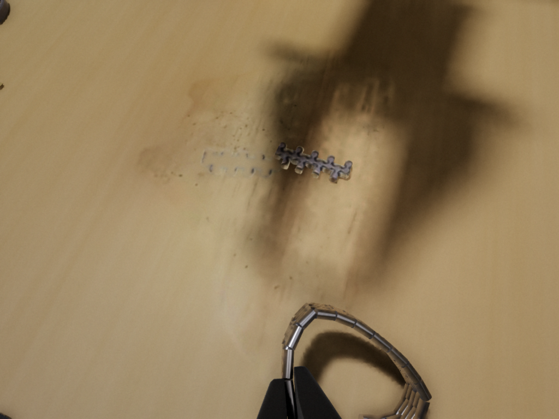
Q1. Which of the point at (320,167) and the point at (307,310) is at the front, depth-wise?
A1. The point at (307,310) is in front.

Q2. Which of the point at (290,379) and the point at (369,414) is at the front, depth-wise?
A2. The point at (290,379) is in front.

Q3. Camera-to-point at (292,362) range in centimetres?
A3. It's 10.3 centimetres away.

